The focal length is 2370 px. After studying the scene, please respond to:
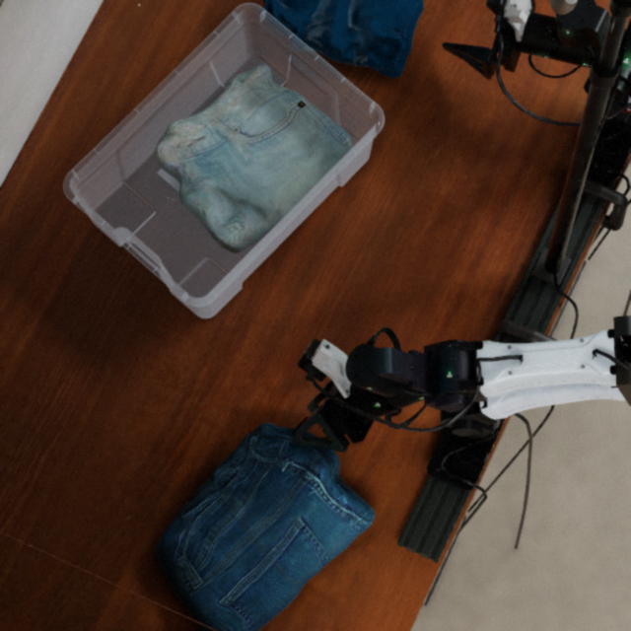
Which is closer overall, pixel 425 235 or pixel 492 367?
pixel 492 367

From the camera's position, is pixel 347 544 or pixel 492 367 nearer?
pixel 492 367

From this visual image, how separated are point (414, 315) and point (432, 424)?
0.160 metres

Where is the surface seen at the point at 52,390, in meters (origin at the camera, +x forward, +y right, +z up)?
(3.307, -0.367, -0.105)

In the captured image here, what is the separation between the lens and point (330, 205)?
3376mm

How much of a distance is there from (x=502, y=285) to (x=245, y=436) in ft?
1.406

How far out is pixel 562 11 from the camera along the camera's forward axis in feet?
8.097

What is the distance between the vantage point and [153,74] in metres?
3.451

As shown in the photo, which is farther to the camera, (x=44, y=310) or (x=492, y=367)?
(x=44, y=310)

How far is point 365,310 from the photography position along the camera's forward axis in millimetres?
3326

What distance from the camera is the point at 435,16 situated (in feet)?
11.356

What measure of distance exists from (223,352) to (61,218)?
0.311 m

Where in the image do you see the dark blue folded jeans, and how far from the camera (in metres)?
(283, 489), 3.187 metres

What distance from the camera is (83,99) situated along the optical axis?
3443mm

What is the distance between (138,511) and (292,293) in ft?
1.237

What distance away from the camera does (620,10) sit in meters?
2.483

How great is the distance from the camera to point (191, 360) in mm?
3313

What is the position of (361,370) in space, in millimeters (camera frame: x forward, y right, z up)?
(3009, 58, -70)
